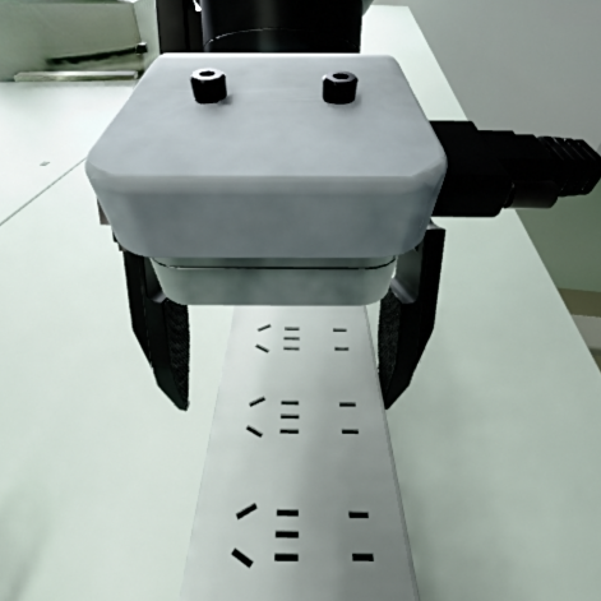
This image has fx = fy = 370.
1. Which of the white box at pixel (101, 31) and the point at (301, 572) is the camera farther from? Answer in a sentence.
As for the white box at pixel (101, 31) and the point at (301, 572), the farther away is the white box at pixel (101, 31).
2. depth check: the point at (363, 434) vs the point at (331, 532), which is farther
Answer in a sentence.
Between the point at (331, 532) and the point at (363, 434), the one that lies farther from the camera is the point at (363, 434).
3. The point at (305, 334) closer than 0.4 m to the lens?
yep
